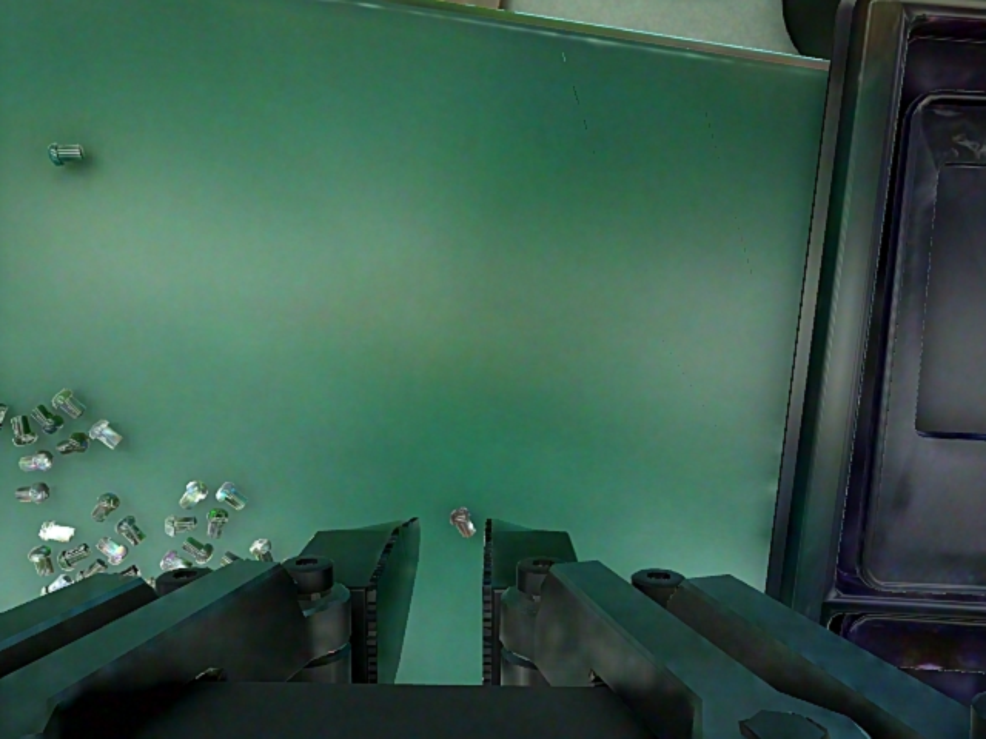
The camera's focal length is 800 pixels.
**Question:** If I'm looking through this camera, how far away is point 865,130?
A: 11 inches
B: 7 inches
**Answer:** B

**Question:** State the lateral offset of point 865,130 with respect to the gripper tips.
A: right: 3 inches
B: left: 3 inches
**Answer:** A

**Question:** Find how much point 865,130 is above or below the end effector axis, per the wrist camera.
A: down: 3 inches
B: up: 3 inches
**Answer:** B

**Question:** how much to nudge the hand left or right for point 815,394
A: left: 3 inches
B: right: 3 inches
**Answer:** B

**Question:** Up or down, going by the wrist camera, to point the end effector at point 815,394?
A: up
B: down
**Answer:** A

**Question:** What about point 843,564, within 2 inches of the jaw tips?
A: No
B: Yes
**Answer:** A

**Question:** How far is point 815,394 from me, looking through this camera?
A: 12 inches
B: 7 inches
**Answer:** B

